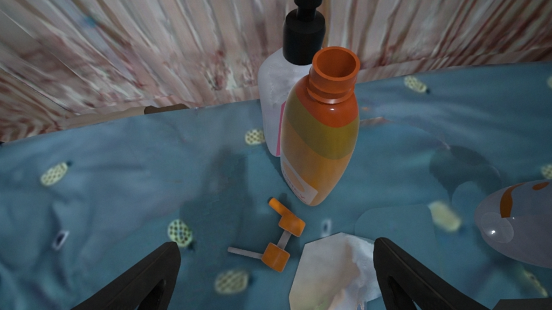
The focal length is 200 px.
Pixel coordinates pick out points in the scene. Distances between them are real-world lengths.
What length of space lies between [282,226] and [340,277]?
9.7cm

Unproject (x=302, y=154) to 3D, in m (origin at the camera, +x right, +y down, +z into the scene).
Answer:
(0.021, -0.001, 0.167)

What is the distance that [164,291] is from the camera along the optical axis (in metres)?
0.084

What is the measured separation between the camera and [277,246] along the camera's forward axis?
25.9cm

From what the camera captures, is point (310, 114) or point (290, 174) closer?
point (310, 114)

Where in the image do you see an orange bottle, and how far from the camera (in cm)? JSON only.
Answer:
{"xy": [331, 119], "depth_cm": 11.8}

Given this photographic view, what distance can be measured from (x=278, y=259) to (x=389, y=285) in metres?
0.178

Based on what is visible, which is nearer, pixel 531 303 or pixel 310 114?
pixel 531 303

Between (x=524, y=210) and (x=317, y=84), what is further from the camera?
(x=524, y=210)

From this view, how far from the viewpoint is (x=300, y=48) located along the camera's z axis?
0.158m

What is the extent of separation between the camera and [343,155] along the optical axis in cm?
14.2

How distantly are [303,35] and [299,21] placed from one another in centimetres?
1.1

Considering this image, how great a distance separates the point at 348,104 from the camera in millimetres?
117

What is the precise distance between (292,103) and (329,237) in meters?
0.208

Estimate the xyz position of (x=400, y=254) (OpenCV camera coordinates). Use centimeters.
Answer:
(5.0, 4.0, 8.1)

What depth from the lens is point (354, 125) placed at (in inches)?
4.94

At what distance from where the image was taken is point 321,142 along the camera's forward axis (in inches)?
5.26

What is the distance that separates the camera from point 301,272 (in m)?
0.260
